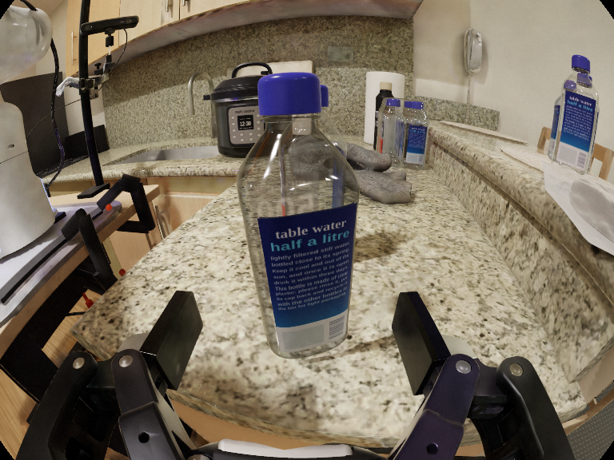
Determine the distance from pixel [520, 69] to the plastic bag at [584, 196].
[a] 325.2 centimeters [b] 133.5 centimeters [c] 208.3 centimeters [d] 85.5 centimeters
b

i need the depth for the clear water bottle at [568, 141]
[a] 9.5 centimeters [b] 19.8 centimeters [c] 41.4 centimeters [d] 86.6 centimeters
b

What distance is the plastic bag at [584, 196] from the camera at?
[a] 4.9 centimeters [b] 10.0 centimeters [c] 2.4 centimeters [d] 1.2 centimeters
b

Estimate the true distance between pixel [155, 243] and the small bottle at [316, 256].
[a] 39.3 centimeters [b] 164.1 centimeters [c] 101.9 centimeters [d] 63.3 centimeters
c

